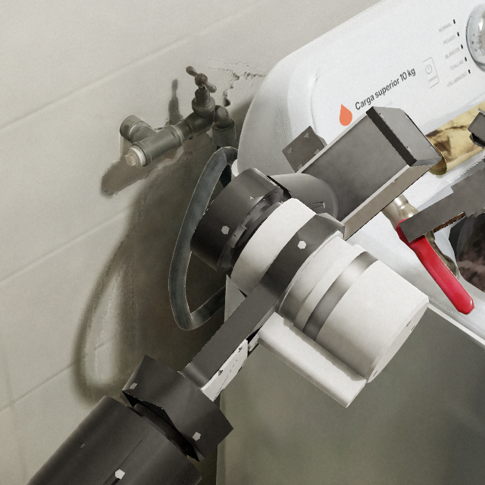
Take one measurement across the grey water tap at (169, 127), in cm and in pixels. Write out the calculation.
Physical size ~ 12.3 cm
Opposite edges: (125, 138), (229, 113)
Size in pixels = sqrt((229 - 125)**2 + (138 - 113)**2) = 107 px
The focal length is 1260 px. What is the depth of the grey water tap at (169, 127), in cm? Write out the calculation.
Depth = focal length * physical size / size in pixels = 1260 * 12.3 / 107 = 144.8 cm
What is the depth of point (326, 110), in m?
1.241
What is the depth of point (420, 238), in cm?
94.0
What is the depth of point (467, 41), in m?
1.385
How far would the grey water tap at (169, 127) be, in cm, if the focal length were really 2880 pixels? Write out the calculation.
Depth = focal length * physical size / size in pixels = 2880 * 12.3 / 107 = 331.1 cm
